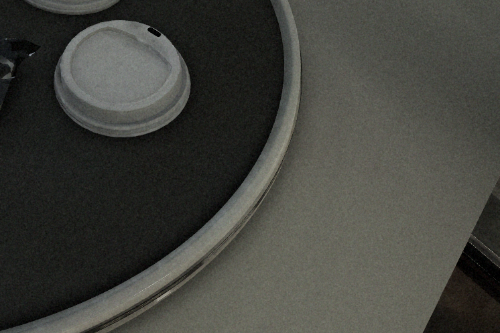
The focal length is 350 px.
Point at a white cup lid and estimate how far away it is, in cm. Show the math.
Pixel: (128, 65)
Edges: (53, 78), (190, 78)
Apparent size = 190 - 53 = 137 px
Real size ≈ 8.9 cm
Distance from the camera = focal length · real size / apparent size = 350 · 8.9 / 137 = 22.7 cm
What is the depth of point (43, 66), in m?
0.239
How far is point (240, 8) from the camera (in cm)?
30.3
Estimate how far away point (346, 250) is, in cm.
24.1
